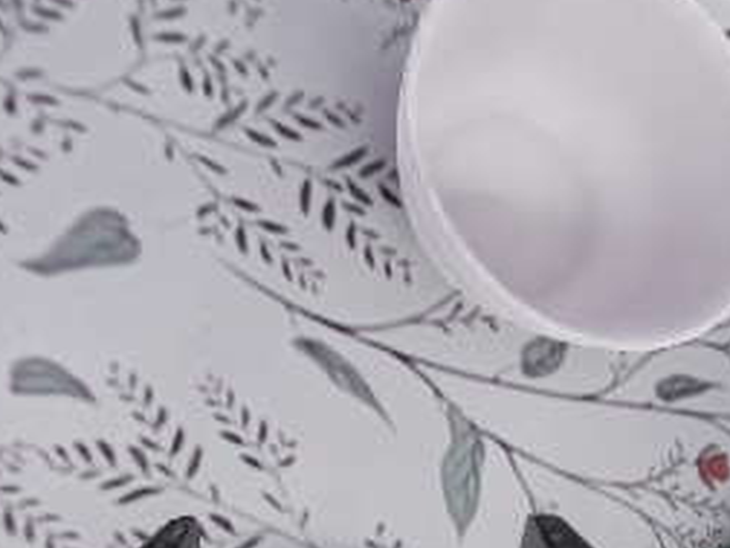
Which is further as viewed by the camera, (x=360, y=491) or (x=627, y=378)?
(x=627, y=378)

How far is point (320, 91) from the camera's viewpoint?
0.26 m

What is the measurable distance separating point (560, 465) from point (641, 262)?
7.1 centimetres

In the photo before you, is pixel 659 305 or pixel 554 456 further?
pixel 554 456

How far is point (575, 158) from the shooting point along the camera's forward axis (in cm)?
27.7

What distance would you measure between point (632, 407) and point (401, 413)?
0.287 feet

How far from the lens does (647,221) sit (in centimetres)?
26.1

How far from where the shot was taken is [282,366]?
0.23 m

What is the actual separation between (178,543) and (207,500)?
14.0cm

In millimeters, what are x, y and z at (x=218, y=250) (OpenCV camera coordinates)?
(-44, -6, 237)

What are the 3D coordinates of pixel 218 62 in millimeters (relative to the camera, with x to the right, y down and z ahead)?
(-46, -66, 252)

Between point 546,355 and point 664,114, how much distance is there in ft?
0.29

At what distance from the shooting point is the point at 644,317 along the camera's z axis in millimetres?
229

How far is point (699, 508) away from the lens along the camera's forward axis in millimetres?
270

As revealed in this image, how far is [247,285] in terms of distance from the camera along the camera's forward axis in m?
0.24

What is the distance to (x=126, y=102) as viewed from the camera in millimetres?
239
